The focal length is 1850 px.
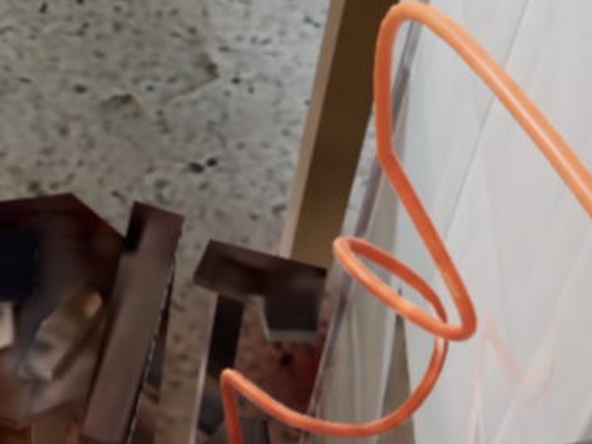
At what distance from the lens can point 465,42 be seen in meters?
0.744

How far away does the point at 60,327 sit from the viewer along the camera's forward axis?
179.4 centimetres

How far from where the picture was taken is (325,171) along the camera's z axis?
225.1 cm

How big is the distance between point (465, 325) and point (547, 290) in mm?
59

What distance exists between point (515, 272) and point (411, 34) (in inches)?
15.14

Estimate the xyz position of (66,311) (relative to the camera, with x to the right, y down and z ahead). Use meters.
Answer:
(-0.222, 0.086, 1.804)

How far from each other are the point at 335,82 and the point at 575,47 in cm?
105.6

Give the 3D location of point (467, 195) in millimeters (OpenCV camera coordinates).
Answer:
(123, -19, 1329)

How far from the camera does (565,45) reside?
1071mm

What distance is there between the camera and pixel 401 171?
1.026 metres

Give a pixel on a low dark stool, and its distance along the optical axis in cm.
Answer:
[119, 316], 174.0 cm

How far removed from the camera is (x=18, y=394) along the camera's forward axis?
1.773 metres

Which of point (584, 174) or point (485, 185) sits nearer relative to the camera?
point (584, 174)

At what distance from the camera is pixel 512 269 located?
46.89 inches

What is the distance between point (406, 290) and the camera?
1.561 metres

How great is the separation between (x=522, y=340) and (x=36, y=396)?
730 millimetres

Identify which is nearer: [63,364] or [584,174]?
[584,174]

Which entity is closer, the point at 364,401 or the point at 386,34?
the point at 386,34
